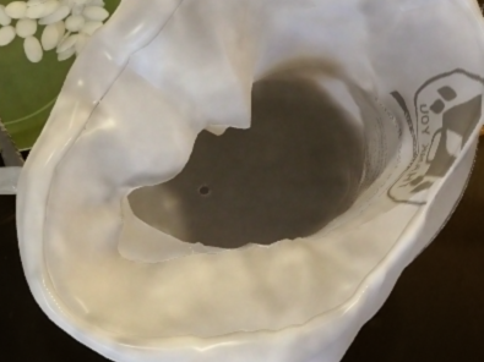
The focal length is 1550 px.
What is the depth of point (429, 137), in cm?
83.5
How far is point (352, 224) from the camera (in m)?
0.835
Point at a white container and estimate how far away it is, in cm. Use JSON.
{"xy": [354, 119], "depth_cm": 95.7}
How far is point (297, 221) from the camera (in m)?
1.060
